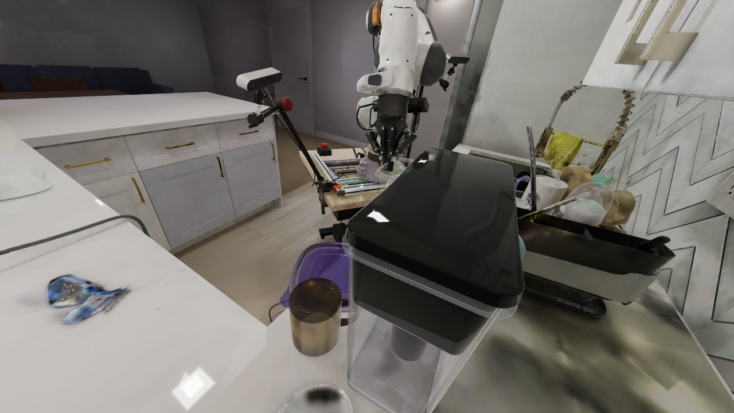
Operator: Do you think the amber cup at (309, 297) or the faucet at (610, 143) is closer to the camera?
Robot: amber cup
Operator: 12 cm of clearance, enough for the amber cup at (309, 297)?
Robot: Yes.
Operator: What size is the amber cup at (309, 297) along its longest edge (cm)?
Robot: 11.0
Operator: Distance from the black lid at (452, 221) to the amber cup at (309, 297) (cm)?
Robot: 22.7
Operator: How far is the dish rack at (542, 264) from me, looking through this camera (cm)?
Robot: 42.5
